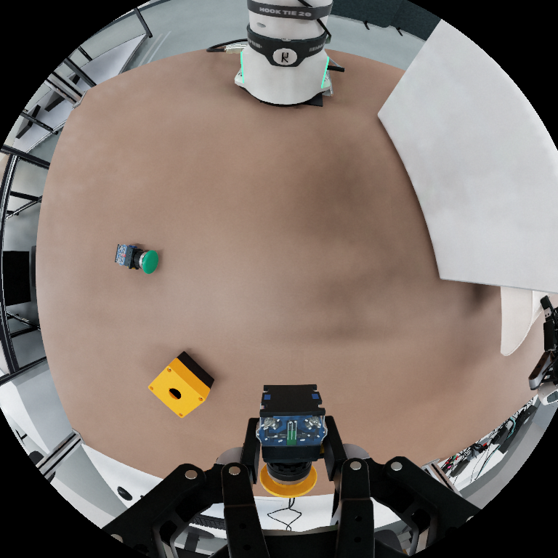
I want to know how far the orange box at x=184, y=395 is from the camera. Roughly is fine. About 27 centimetres.
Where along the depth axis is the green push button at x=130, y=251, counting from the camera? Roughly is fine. About 29 centimetres.
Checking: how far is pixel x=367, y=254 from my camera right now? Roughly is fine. About 33 centimetres.
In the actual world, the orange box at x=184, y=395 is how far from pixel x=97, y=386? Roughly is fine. About 32 centimetres.
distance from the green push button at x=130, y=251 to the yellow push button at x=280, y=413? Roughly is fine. About 34 centimetres.
